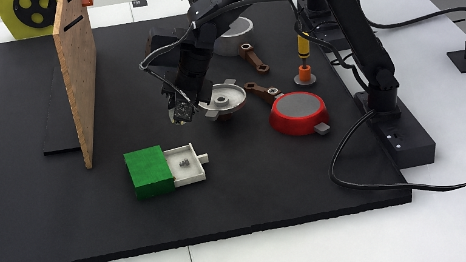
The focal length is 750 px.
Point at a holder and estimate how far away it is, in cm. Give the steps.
Position in the image: (303, 79)
Edge pixels: (295, 76), (315, 76)
Span in pixels = 315 - 295 = 20 px
True span ≈ 4.9 cm
Distance from the camera = focal length × true span / span in pixels = 750 × 4.9 / 20 = 183.8 cm
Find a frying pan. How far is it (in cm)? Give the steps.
Position in the image: (298, 114)
Edge pixels: (270, 113), (328, 113)
Span in pixels = 328 - 270 = 58 px
True span ≈ 13.2 cm
Distance from the camera = focal length × true span / span in pixels = 750 × 13.2 / 58 = 170.7 cm
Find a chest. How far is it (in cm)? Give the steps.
Position in the image: (152, 162)
Edge pixels: (129, 177), (208, 156)
Span in pixels = √((208 - 129)² + (177 - 156)²) = 82 px
True span ≈ 17.4 cm
Distance from the camera = focal length × true span / span in pixels = 750 × 17.4 / 82 = 159.1 cm
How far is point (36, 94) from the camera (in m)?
1.930
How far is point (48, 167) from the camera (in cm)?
166.0
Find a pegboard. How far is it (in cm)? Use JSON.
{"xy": [77, 75], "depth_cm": 163.1}
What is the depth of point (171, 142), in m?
1.695
